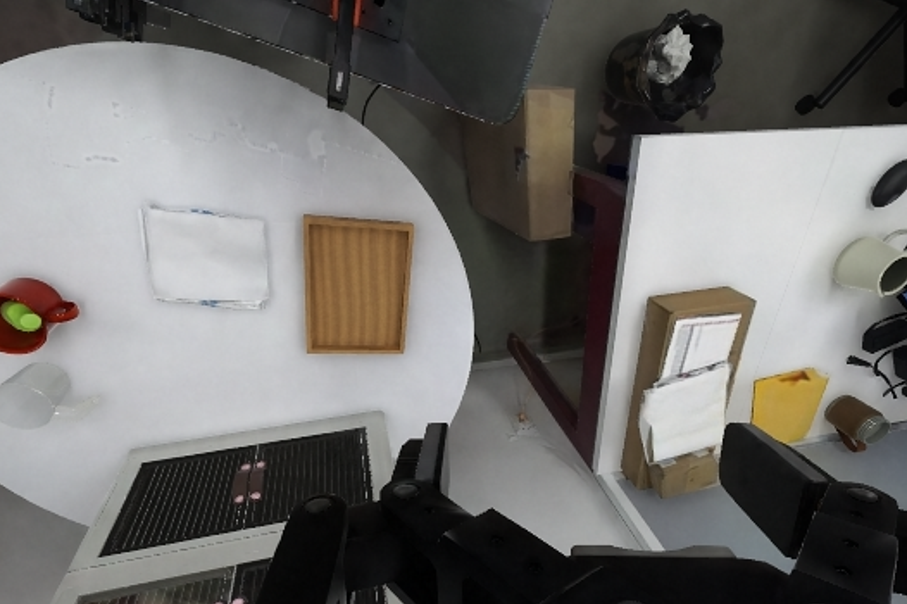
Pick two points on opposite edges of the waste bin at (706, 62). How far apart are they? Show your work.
Actual span ≈ 28.6 cm
Edges: (622, 38), (715, 83)
Span in pixels = √((715 − 622)² + (83 − 38)²) = 103 px
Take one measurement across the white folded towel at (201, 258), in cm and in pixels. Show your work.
Actual span ≈ 14.7 cm
Edges: (197, 303), (207, 210)
Span in pixels = √((207 − 197)² + (303 − 210)²) = 94 px
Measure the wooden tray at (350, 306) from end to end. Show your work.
Actual span ≈ 20.5 cm
Edges: (355, 344), (358, 227)
Span in pixels = √((358 − 355)² + (344 − 227)²) = 117 px
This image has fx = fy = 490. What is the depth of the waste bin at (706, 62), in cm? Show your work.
Depth = focal length × actual span / span in pixels = 490 × 28.6 / 103 = 136.1 cm
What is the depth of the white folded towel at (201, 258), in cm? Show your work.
Depth = focal length × actual span / span in pixels = 490 × 14.7 / 94 = 76.6 cm
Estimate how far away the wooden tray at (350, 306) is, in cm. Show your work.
Depth = focal length × actual span / span in pixels = 490 × 20.5 / 117 = 85.9 cm
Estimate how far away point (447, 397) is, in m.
0.992
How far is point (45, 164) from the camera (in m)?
0.656
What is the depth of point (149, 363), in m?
0.822
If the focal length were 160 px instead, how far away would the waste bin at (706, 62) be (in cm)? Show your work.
Depth = focal length × actual span / span in pixels = 160 × 28.6 / 103 = 44.4 cm
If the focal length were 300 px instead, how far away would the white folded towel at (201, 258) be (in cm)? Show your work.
Depth = focal length × actual span / span in pixels = 300 × 14.7 / 94 = 46.9 cm
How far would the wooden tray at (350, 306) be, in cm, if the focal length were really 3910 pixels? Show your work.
Depth = focal length × actual span / span in pixels = 3910 × 20.5 / 117 = 685.1 cm
